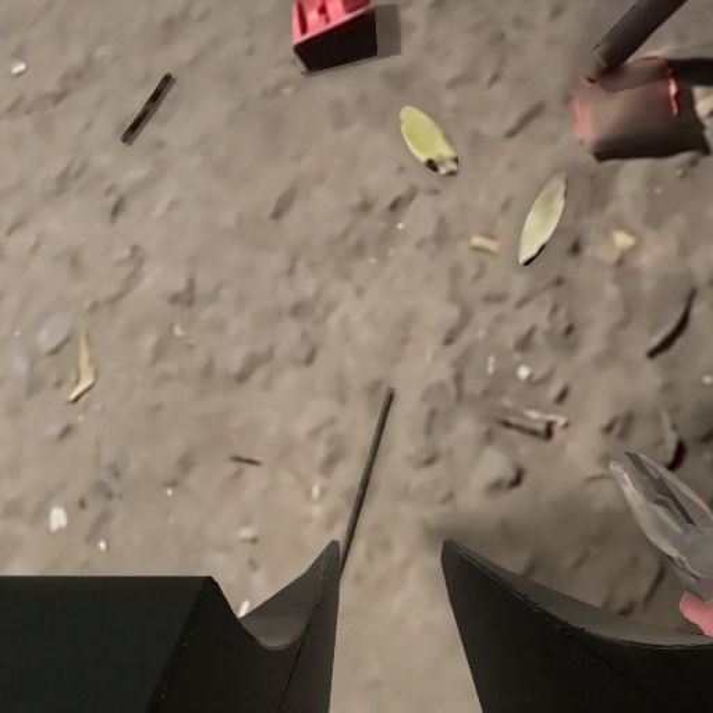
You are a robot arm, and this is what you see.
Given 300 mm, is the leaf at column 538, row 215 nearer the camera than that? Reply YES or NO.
YES
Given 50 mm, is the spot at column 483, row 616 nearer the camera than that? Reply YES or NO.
NO
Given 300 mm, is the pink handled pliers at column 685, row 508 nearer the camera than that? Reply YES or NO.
YES
